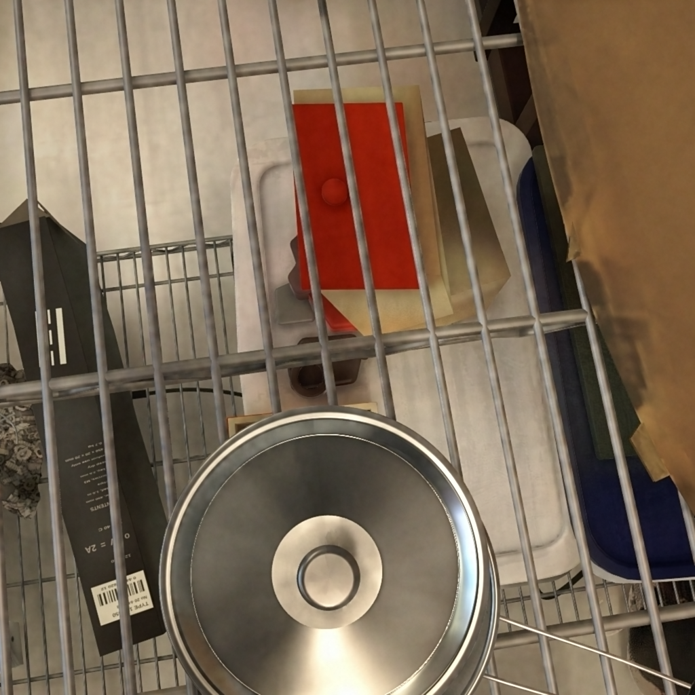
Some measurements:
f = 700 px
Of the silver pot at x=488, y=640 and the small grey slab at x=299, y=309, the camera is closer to the silver pot.
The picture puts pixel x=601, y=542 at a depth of 628 mm.
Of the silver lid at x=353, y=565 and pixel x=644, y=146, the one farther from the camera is pixel x=644, y=146.
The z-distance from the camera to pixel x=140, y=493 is 748 mm.
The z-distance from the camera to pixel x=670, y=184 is 239 mm.
